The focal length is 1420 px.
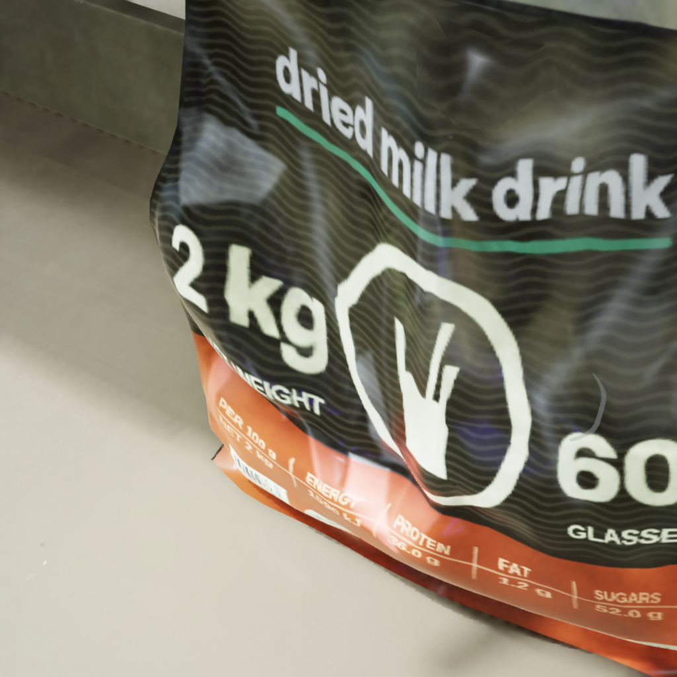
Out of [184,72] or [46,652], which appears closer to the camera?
[184,72]

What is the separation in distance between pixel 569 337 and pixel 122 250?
16.24 inches

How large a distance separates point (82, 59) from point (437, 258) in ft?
1.535

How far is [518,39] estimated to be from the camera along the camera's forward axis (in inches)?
18.37

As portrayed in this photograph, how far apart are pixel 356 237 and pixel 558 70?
11.3cm

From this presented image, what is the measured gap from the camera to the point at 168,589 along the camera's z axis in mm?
668

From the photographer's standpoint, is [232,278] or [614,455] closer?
[614,455]

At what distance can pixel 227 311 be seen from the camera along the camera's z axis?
23.40 inches

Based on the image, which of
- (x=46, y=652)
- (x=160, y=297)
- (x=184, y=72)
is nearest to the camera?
(x=184, y=72)

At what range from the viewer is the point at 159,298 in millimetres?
811

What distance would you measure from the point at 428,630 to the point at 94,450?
0.207 m

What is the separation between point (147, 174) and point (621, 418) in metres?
0.475

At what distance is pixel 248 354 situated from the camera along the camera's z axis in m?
0.599

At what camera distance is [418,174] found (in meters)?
0.484

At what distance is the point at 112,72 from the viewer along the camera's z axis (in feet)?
2.890

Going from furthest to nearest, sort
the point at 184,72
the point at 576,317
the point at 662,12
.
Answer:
1. the point at 184,72
2. the point at 576,317
3. the point at 662,12

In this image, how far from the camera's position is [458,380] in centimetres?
51.9

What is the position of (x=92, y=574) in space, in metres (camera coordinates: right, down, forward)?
(-0.118, 0.113, 0.679)

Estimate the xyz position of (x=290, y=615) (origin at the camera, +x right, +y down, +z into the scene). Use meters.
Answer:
(-0.022, 0.127, 0.650)

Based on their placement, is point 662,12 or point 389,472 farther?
point 389,472

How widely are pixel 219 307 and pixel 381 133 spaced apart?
0.426 feet

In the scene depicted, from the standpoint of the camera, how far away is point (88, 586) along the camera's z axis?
0.674m

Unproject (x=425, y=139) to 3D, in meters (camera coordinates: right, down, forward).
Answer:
(0.029, -0.067, 0.478)
